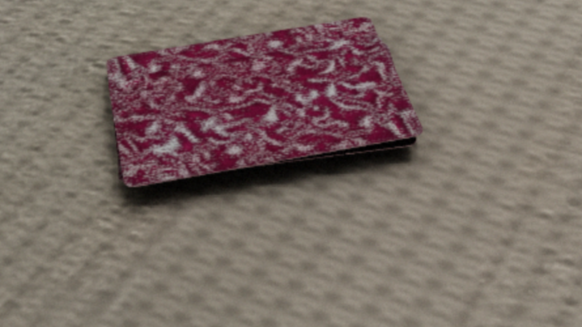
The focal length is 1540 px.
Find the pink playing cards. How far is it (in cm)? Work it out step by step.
Location: (309, 98)
Edge pixels: (116, 134), (402, 84)
Size in the image = sqrt((402 - 116)^2 + (134 - 84)^2) = 290 px
True size: about 8.6 cm
Depth = focal length * true size / size in the image = 1540 * 8.6 / 290 = 45.7 cm
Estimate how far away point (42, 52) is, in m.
0.510
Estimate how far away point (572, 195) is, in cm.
42.3
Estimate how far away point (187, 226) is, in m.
0.424
